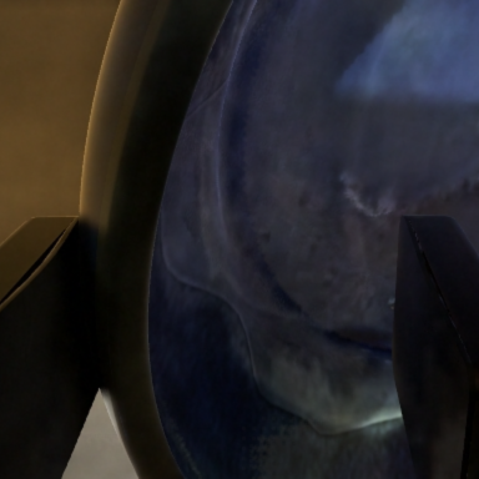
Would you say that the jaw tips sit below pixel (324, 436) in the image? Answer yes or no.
No.
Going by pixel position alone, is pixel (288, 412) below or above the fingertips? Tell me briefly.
Pixel (288, 412) appears below the fingertips in the picture.
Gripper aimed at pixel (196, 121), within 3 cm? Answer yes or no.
Yes.
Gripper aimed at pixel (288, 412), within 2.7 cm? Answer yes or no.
No.
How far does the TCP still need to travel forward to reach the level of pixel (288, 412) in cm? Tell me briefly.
Only counting the approach direction, pixel (288, 412) is forward of the fingertip plane by 3.4 cm.
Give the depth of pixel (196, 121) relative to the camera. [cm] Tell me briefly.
The camera is separated from pixel (196, 121) by 9.1 cm.
